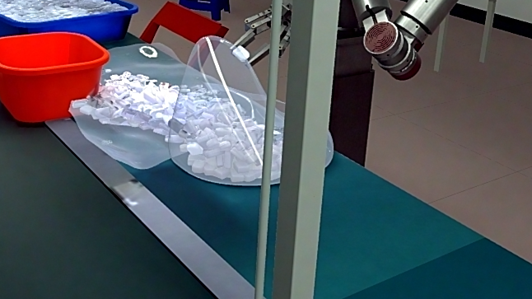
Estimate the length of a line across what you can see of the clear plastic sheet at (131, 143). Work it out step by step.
Actual size ≈ 19.4 cm
Opposite edges: (75, 121), (169, 158)
Size in the image = √((169 - 75)² + (158 - 121)²) = 101 px
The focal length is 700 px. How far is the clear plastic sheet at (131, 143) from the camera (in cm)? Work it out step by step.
Distance = focal length · actual size / size in the image = 700 · 19.4 / 101 = 134.5 cm
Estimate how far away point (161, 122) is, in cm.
140.2
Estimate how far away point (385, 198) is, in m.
1.23
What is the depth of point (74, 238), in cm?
105.2
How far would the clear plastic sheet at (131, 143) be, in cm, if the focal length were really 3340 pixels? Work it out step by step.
Distance = focal length · actual size / size in the image = 3340 · 19.4 / 101 = 641.5 cm
